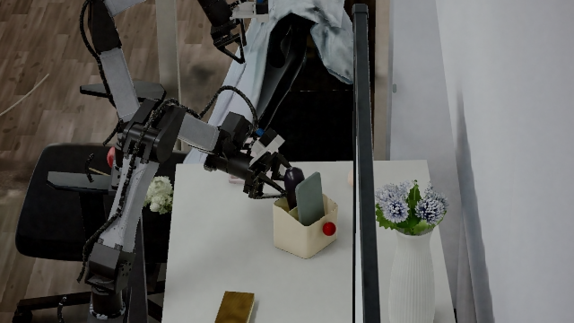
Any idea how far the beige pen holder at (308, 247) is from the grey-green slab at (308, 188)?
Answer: 0.4 ft
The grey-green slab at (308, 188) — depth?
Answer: 11.9 ft
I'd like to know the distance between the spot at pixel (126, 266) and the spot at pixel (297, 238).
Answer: 1.4 ft
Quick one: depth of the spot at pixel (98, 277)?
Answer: 11.4 ft
